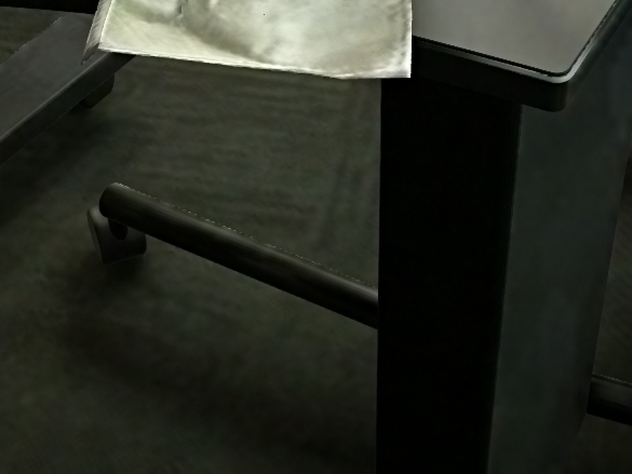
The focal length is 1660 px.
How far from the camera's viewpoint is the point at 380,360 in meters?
0.807

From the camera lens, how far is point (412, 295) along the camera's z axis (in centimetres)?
76.6

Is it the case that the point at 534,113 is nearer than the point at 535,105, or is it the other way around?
the point at 535,105

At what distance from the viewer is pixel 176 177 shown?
150.0 centimetres

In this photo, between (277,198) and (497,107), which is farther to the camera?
(277,198)

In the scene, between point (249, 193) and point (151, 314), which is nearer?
point (151, 314)

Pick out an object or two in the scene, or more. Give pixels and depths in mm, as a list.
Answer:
- table [456,186]: 707 mm

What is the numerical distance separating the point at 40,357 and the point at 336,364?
0.794ft

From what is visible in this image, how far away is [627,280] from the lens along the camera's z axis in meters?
1.398

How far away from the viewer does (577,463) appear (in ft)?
4.168

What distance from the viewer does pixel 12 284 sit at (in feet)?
4.647

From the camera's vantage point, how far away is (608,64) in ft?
2.771

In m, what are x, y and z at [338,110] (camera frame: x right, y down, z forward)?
(0.021, -0.119, 1.556)

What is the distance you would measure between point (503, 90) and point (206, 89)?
1.048 metres

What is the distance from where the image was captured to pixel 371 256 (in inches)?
56.13

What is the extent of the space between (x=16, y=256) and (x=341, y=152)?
30.8 cm

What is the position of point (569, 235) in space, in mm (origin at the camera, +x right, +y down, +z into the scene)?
(136, -1, 889)

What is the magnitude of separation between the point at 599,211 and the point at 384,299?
24.0cm
